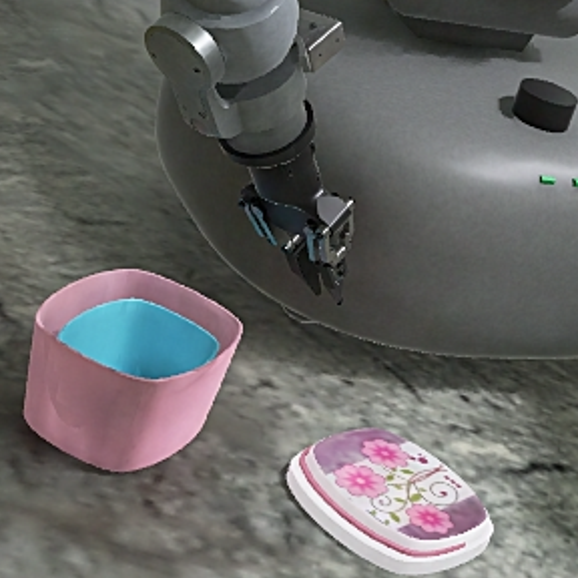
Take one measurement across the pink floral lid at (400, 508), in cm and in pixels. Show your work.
True size: about 17.2 cm
Edges: (309, 447), (474, 557)
Size in pixels = sqrt((474 - 309)^2 + (557 - 447)^2) = 198 px
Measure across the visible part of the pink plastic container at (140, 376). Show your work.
True size: about 16.2 cm
Edges: (34, 332), (210, 405)
Size in pixels = sqrt((210 - 34)^2 + (405 - 332)^2) = 191 px
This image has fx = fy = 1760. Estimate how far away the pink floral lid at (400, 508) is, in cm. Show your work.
Distance = focal length * true size / size in pixels = 1760 * 17.2 / 198 = 152.9 cm
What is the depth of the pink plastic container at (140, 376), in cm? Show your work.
Distance = focal length * true size / size in pixels = 1760 * 16.2 / 191 = 149.3 cm
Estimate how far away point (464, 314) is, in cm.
167.9
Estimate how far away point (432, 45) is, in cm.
182.4
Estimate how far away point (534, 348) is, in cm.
174.7
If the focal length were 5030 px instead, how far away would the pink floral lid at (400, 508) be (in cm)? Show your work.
Distance = focal length * true size / size in pixels = 5030 * 17.2 / 198 = 436.9 cm
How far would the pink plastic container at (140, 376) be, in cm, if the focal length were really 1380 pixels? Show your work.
Distance = focal length * true size / size in pixels = 1380 * 16.2 / 191 = 117.0 cm
